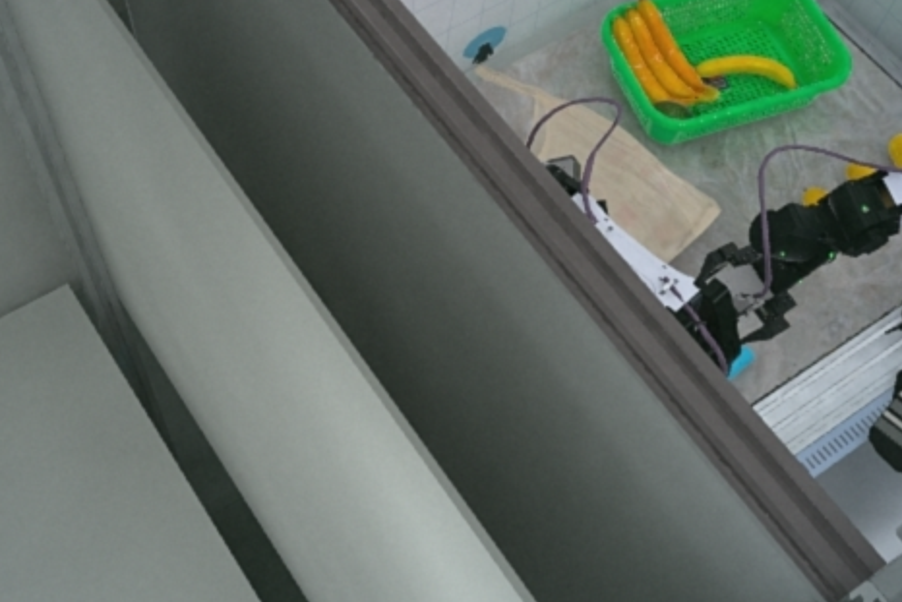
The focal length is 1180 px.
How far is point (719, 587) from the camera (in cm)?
76.1
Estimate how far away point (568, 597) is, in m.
1.06
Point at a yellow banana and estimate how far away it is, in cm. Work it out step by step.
Position in the image: (717, 64)
Endpoints: (702, 62), (793, 76)
Apparent size = √((793 − 702)² + (76 − 62)²) = 92 px
Actual size ≈ 15.5 cm
Depth = focal length × actual size ÷ apparent size = 1180 × 15.5 ÷ 92 = 198.8 cm
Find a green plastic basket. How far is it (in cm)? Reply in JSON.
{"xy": [779, 0], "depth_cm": 203.7}
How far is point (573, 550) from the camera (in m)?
0.98
